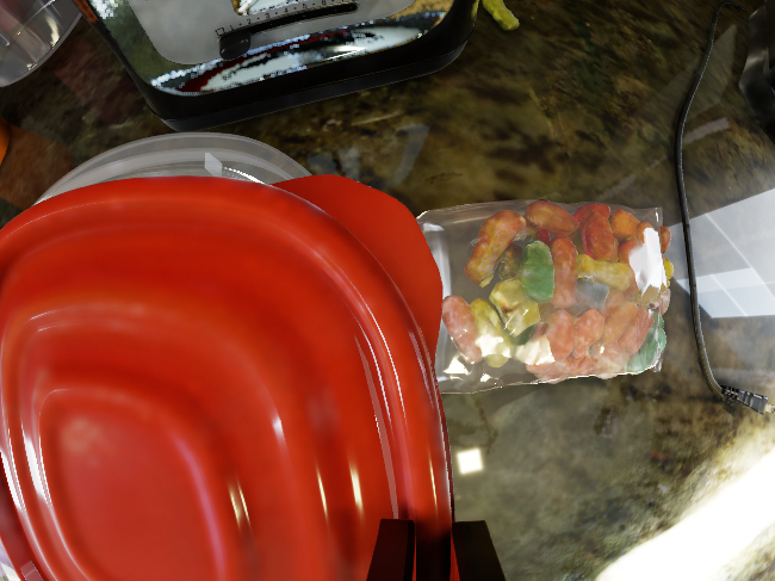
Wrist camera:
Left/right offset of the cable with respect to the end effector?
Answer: It's 181 millimeters right.
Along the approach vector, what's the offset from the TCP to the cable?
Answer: Close to 95 millimeters.
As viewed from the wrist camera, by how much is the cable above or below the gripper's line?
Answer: Around 2 millimeters up, I think.
